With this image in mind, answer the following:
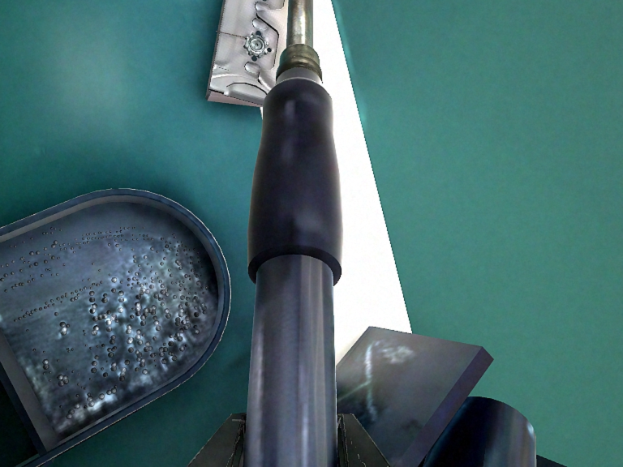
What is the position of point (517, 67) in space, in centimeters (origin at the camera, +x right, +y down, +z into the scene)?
(11.8, -9.5, 31.4)

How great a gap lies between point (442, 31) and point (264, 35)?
108mm

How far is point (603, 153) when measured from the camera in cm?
32.8

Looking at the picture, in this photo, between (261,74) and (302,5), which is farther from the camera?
(261,74)

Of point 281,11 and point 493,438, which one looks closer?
point 493,438

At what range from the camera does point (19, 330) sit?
207 mm

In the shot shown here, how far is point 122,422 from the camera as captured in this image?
0.713 feet

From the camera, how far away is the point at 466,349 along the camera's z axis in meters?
0.182

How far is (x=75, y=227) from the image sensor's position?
0.219m

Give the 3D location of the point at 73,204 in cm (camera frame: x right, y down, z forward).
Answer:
(-8.3, -1.0, 19.2)

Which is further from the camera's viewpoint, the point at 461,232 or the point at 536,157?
the point at 536,157

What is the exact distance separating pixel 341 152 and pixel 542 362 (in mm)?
155

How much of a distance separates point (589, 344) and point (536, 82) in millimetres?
152

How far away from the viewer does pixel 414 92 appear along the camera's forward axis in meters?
0.288

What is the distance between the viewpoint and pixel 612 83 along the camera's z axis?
1.111ft

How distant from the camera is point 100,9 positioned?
0.777 feet

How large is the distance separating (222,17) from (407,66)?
0.332 feet
